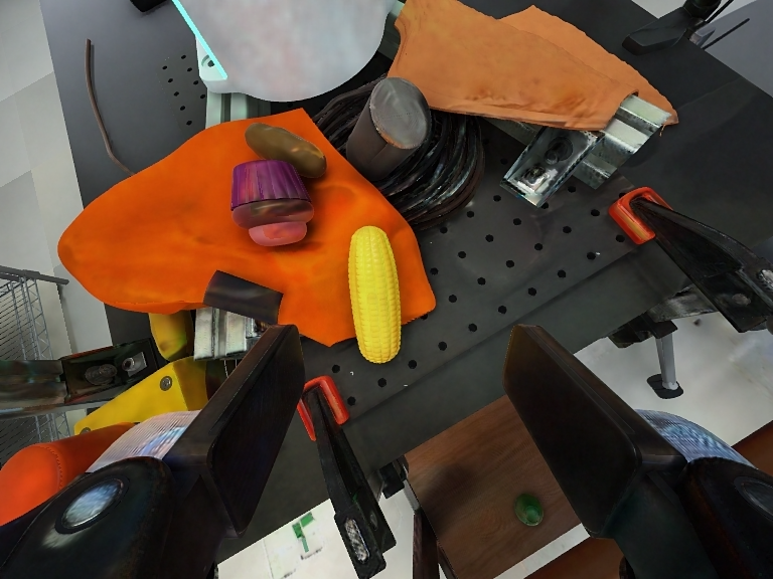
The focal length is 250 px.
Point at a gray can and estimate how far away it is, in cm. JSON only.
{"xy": [383, 142], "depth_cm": 15.8}
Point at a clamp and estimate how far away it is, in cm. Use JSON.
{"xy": [739, 297], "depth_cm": 14.8}
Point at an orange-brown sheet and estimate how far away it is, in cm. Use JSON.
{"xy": [547, 53], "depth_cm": 17.7}
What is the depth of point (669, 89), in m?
0.225
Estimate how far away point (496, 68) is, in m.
0.180
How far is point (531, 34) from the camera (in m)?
0.183
